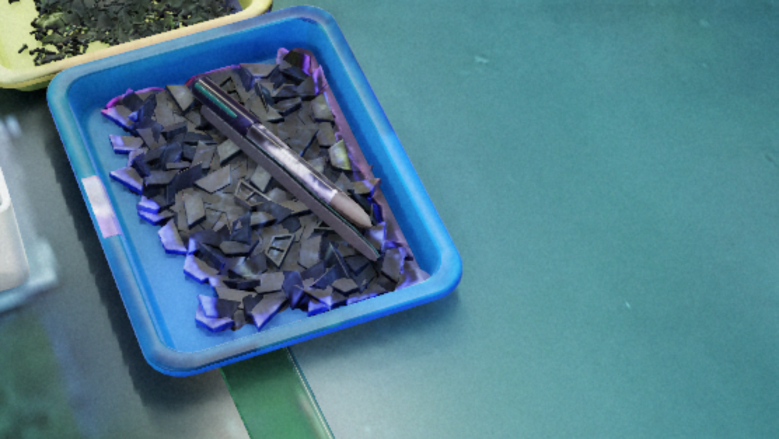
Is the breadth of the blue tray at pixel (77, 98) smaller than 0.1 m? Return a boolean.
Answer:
False
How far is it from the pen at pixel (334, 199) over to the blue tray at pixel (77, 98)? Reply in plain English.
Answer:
roughly 0.172 m
